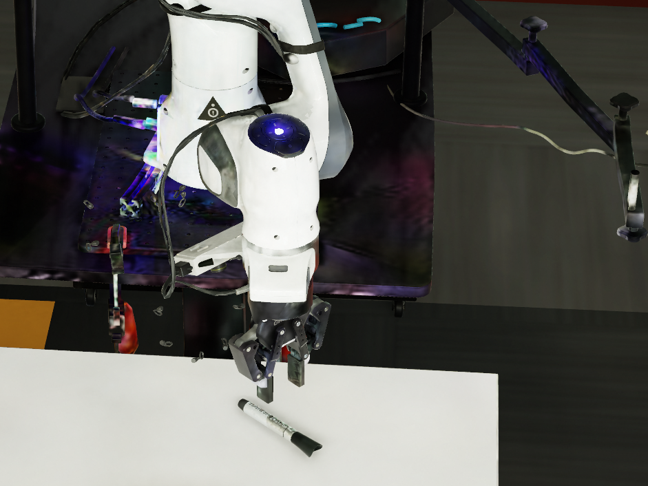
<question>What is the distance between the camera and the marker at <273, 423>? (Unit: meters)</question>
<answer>2.97</answer>
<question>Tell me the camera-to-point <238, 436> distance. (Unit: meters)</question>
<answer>2.97</answer>
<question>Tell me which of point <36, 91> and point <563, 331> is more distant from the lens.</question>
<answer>point <563, 331></answer>
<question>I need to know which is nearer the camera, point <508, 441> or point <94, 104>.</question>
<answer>point <94, 104></answer>
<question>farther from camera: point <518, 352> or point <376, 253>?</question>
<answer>point <518, 352></answer>
